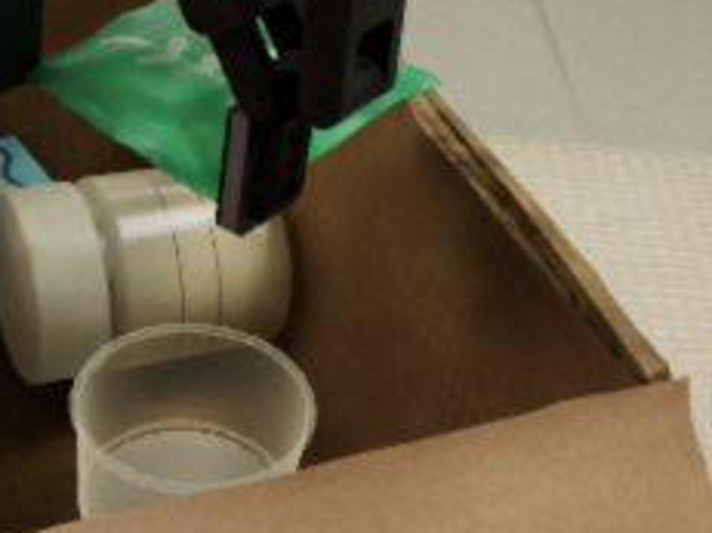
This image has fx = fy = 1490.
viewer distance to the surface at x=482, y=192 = 465 mm.
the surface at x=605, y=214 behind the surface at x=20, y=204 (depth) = 203 mm.
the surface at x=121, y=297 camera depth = 563 mm.
